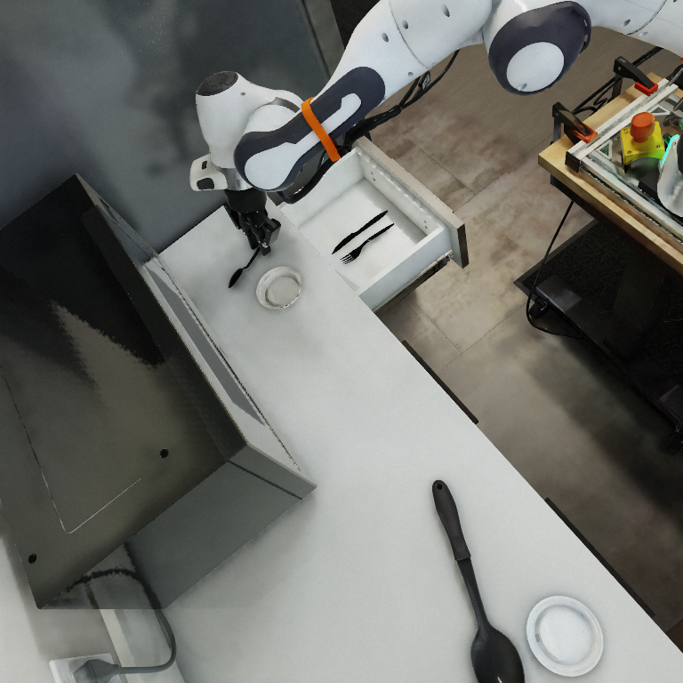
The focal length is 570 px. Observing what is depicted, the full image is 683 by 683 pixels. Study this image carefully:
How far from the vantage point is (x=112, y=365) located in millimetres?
770

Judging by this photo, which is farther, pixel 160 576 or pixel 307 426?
pixel 307 426

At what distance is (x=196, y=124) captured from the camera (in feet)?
3.59

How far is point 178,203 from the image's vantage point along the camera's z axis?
3.926ft

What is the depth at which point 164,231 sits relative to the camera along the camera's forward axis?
122.7 cm

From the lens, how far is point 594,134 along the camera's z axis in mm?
1173

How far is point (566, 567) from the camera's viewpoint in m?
0.79

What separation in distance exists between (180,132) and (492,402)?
1207mm

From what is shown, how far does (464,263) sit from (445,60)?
1611 mm

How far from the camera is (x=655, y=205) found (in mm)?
1096

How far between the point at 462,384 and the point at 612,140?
873mm

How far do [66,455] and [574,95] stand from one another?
7.272 ft

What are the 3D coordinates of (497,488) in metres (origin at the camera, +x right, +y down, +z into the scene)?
(0.236, 0.222, 0.858)

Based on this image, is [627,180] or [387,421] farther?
[627,180]

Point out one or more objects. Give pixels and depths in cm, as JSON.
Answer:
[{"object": "microwave", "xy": [146, 431], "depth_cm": 71.2}, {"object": "black serving spoon", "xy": [487, 643], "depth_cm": 77.6}, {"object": "white round dish", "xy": [282, 290], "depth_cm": 111.5}]

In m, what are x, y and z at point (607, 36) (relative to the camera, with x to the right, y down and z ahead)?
(1.064, -1.221, 2.269)

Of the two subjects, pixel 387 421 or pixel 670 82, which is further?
pixel 670 82

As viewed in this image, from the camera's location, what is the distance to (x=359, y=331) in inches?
40.65
